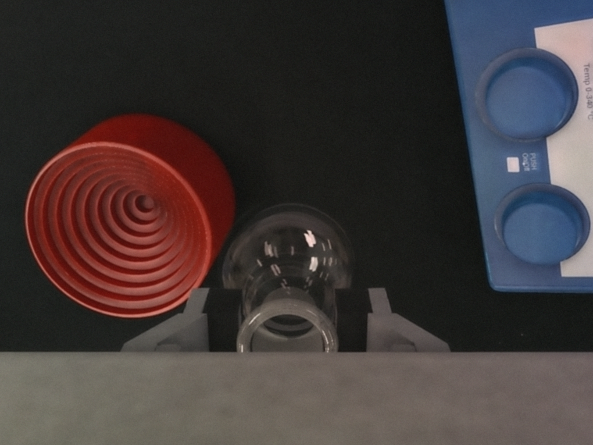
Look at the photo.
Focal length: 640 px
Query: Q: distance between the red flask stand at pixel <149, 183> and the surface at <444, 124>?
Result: 15.4 cm
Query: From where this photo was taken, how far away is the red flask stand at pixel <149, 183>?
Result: 33.2 cm
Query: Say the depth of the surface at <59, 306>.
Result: 39.9 cm
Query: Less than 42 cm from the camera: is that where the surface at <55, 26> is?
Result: yes
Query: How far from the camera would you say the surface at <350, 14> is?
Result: 31.0 cm
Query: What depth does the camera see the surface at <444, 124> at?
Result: 32.6 cm
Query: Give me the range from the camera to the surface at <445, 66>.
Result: 31.5 cm
